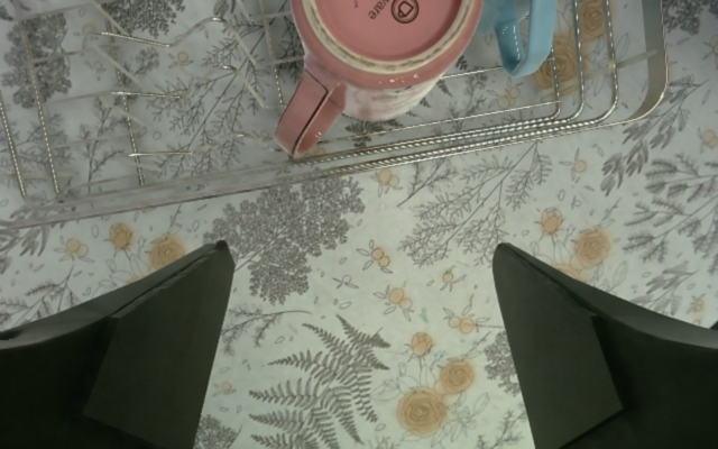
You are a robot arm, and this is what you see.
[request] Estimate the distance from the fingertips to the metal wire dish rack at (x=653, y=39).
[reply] It's 0.204 m.
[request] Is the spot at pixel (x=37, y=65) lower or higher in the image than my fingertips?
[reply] The spot at pixel (x=37, y=65) is higher in the image.
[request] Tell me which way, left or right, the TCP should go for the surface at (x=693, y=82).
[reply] Pretty sure it's right.
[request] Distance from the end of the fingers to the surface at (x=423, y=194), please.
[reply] That's about 0.215 m.
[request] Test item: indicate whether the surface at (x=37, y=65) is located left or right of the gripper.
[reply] It's left for the surface at (x=37, y=65).
